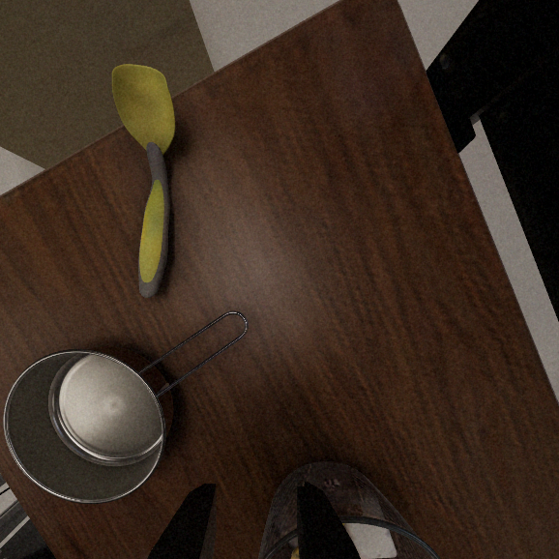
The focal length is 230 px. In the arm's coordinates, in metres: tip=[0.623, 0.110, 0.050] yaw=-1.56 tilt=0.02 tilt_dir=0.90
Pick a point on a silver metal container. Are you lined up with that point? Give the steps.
Silver metal container: pixel (117, 409)
Where the gripper would land: (260, 415)
Gap right in the picture ≈ -0.107 m
Gap up in the picture ≈ 0.005 m
Picture right, in the arm's axes = (cos(yaw), sin(yaw)) = (cos(-1.56), sin(-1.56)) = (0.011, -1.000)
Picture up, in the arm's axes = (-sin(yaw), cos(yaw)) = (1.000, 0.011)
Move = gap right × picture right + gap up × picture up = -0.107 × (0.011, -1.000) + 0.005 × (1.000, 0.011) = (0.004, 0.107) m
Goal = tip + move = (0.623, 0.110) + (0.004, 0.107) = (0.627, 0.217) m
Length of the move = √(0.004² + 0.107²) = 0.107 m
Lined up (within 0.02 m)? 0.107 ≥ 0.02, so no
